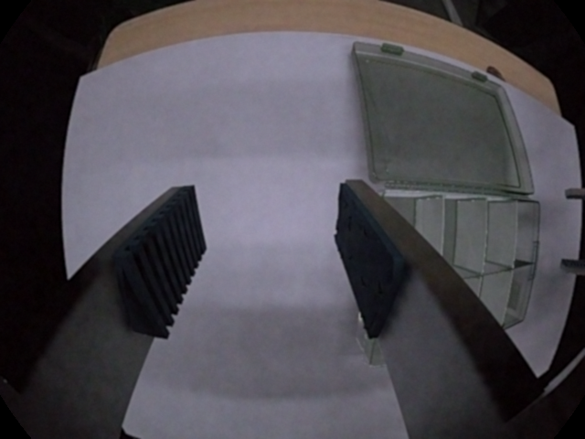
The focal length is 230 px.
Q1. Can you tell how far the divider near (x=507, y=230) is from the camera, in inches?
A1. 6.0in

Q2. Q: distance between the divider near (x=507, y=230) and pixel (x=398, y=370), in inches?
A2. 8.6in

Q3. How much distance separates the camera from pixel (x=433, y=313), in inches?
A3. 1.0in

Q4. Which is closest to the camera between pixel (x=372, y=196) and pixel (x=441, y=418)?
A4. pixel (x=441, y=418)

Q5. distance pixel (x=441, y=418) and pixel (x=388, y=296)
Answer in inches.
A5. 0.9in

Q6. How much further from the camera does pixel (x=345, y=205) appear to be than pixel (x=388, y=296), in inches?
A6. 1.0in

